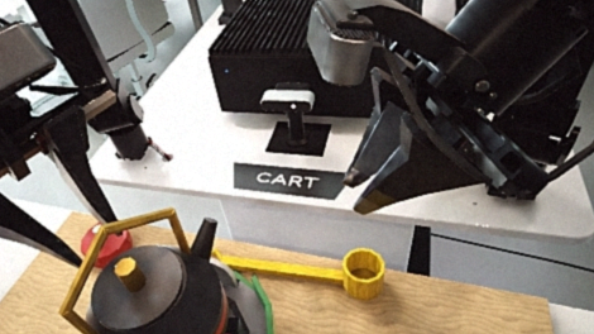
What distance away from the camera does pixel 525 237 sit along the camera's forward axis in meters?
0.542

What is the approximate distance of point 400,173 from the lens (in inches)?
10.07

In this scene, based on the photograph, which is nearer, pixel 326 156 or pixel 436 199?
pixel 436 199

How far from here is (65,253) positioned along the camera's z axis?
0.220 m

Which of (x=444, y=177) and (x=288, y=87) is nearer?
(x=444, y=177)

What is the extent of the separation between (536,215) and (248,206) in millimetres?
512

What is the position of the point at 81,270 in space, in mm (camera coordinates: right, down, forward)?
(-120, 57, 204)

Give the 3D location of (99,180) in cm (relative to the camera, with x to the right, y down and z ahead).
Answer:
(-36.2, 2.4, 68.1)

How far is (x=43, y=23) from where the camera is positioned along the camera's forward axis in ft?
1.614

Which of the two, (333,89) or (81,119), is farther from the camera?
(333,89)

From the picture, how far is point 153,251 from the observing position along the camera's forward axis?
264 millimetres

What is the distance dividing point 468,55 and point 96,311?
0.261 metres

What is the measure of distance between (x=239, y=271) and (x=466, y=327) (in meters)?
0.223

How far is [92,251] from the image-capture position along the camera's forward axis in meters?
0.205

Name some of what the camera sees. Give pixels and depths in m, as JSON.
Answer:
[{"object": "kettle lid", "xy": [143, 300], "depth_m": 0.236}, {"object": "ladle", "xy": [364, 267], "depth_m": 0.424}]

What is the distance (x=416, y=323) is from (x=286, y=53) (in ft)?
1.503

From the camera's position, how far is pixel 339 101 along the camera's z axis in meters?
0.706

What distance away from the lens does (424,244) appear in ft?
4.133
